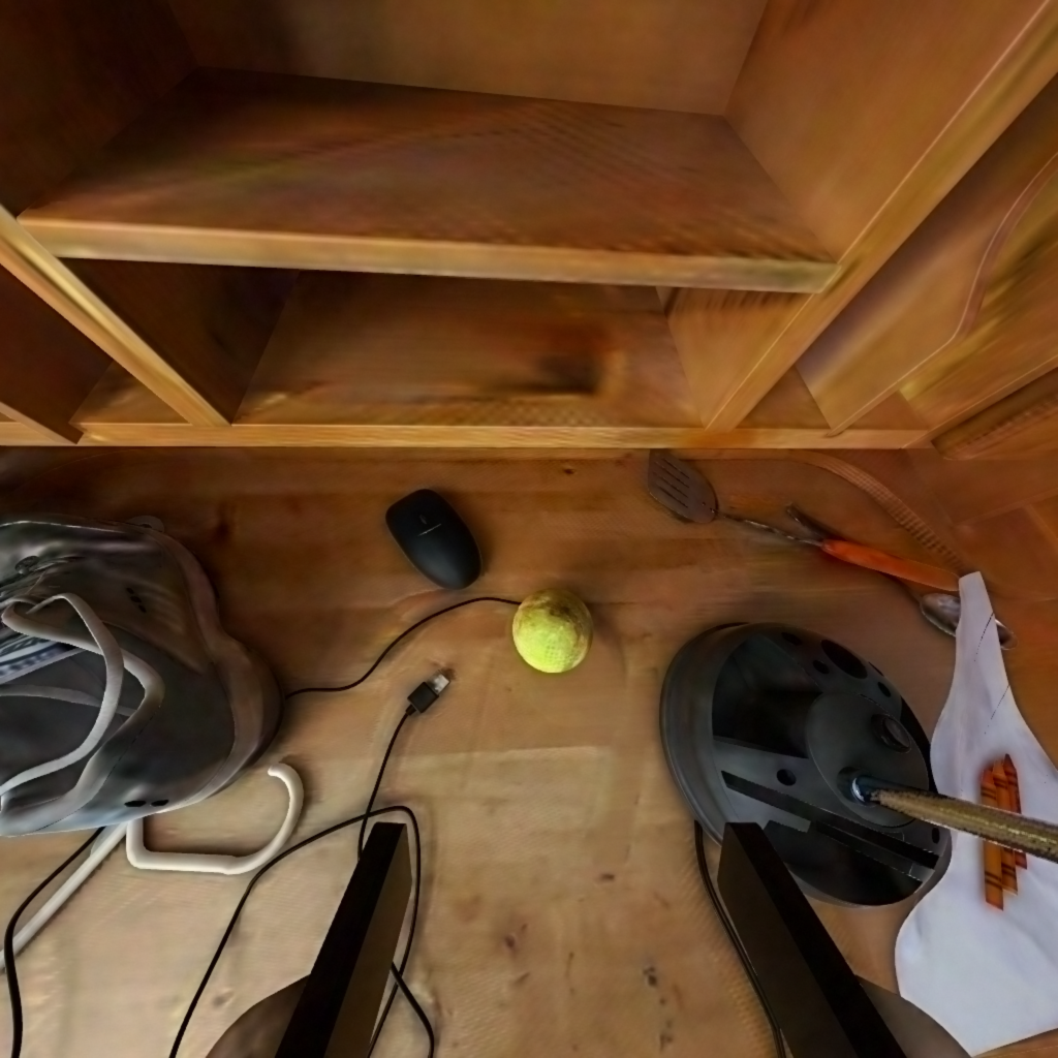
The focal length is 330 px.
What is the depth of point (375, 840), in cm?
7.6
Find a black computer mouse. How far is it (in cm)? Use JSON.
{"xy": [413, 519], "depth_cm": 29.9}
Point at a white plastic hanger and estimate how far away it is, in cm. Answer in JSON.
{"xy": [229, 864], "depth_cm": 20.9}
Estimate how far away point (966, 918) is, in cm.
22.8
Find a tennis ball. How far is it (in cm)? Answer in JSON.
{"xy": [555, 621], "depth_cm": 23.3}
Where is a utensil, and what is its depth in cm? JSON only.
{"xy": [933, 604], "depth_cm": 32.4}
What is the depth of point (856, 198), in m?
0.11
